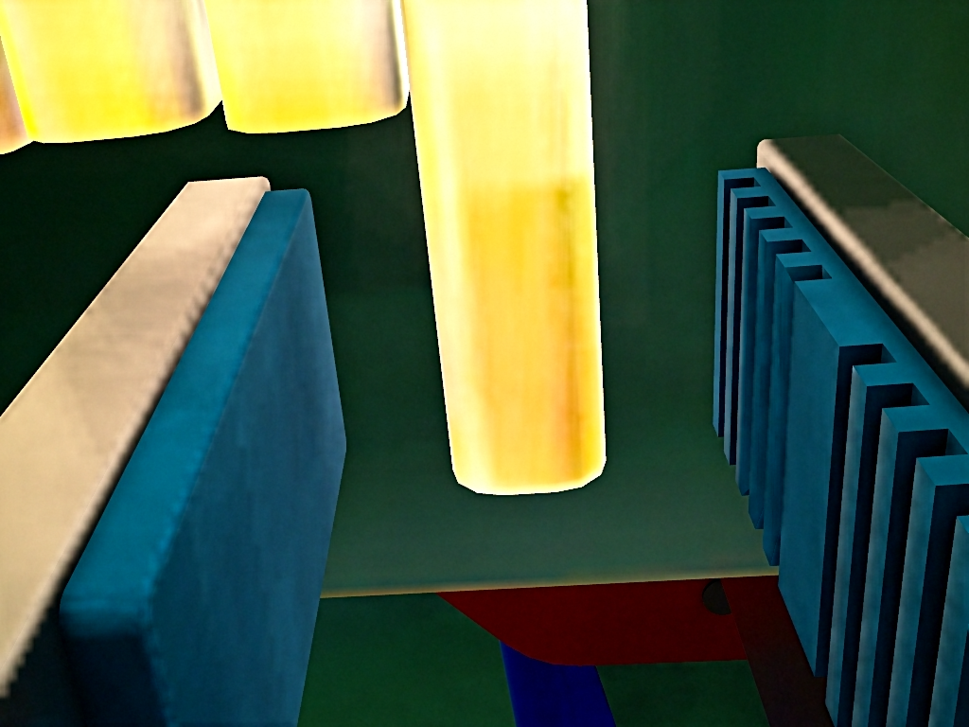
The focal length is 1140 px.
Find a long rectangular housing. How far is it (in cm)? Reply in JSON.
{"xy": [496, 131], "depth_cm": 7.2}
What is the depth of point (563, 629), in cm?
72.7
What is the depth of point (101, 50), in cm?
7.0
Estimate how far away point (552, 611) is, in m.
0.720
